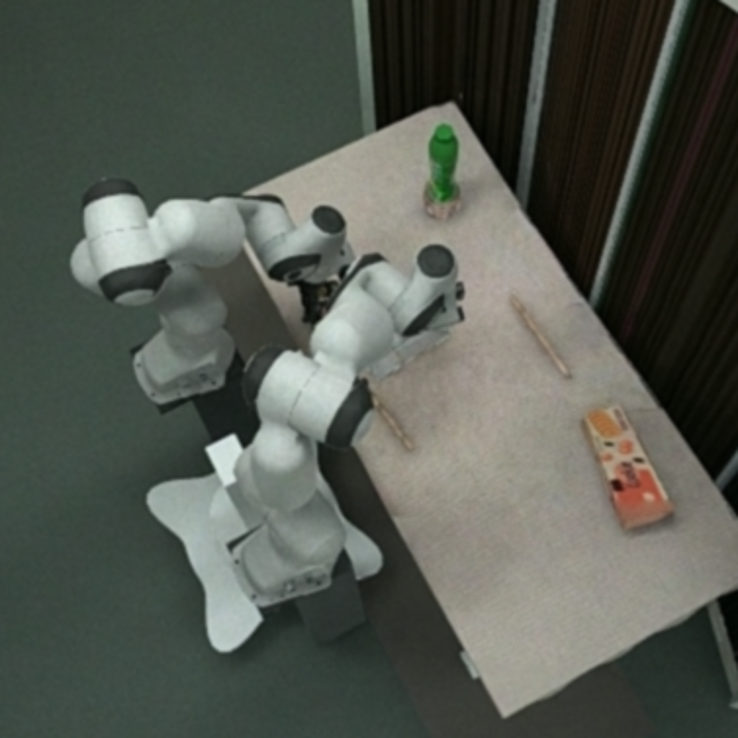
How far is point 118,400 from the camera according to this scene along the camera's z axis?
3280 mm

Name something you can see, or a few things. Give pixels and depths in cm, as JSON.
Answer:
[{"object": "green bottle", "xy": [437, 184], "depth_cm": 257.7}]

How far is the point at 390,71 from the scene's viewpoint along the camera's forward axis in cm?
289.5

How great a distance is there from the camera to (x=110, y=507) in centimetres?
316.2

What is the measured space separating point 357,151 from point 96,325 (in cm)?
104.6

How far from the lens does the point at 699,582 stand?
2.352m

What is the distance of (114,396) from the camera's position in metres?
3.285

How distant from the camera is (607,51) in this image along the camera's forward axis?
6.882 ft

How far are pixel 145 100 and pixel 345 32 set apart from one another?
68.2 centimetres

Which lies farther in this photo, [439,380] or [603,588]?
[439,380]

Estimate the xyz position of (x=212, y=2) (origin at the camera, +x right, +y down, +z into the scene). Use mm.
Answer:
(-520, -1214, 3806)

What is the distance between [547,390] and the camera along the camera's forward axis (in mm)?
2522

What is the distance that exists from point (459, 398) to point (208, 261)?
2.441 feet

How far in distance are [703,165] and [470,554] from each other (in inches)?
36.45

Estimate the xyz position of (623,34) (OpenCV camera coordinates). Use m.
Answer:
(0.444, -0.584, 1.997)

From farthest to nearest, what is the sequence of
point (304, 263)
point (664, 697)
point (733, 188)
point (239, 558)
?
point (664, 697) > point (239, 558) > point (304, 263) > point (733, 188)

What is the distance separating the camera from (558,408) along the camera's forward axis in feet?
8.222

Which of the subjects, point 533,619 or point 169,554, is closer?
point 533,619
